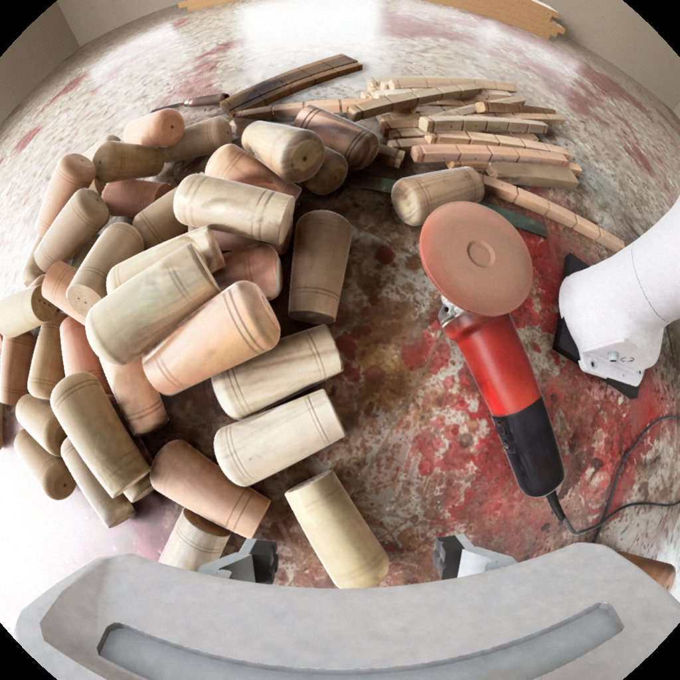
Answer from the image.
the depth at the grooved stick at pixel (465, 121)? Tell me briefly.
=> The grooved stick at pixel (465, 121) has a depth from the camera of 39.6 cm.
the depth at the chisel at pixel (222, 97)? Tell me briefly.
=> The chisel at pixel (222, 97) has a depth from the camera of 46.3 cm.
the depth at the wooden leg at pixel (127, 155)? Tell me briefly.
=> The wooden leg at pixel (127, 155) has a depth from the camera of 31.5 cm.
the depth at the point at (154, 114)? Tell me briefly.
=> The point at (154, 114) has a depth from the camera of 32.0 cm.
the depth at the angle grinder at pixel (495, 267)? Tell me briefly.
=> The angle grinder at pixel (495, 267) has a depth from the camera of 26.7 cm.
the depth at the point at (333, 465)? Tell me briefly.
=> The point at (333, 465) has a depth from the camera of 32.0 cm.
